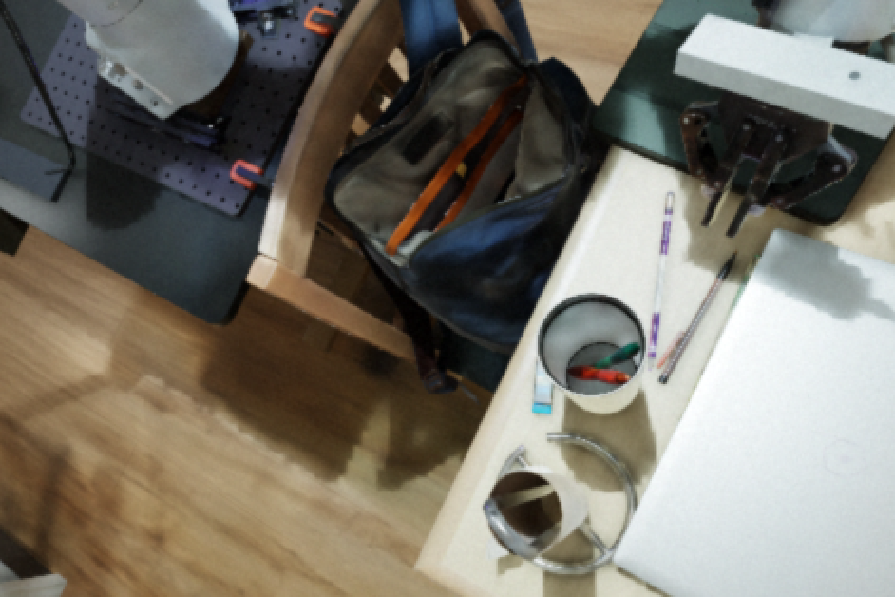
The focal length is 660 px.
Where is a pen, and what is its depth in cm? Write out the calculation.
Location: (702, 308)
Opposite edges: (661, 382), (736, 251)
Size in the image = √((736 − 661)² + (382 − 251)²) = 151 px
Actual size ≈ 14.5 cm
Depth = focal length × actual size / size in the image = 660 × 14.5 / 151 = 63.4 cm
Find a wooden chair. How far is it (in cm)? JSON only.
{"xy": [282, 225], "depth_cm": 71.7}
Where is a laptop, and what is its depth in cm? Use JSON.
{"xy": [846, 421], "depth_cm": 56.4}
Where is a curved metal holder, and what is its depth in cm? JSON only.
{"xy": [493, 502], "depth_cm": 38.3}
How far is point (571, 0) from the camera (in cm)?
159.0
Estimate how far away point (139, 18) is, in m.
0.723
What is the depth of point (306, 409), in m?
1.631
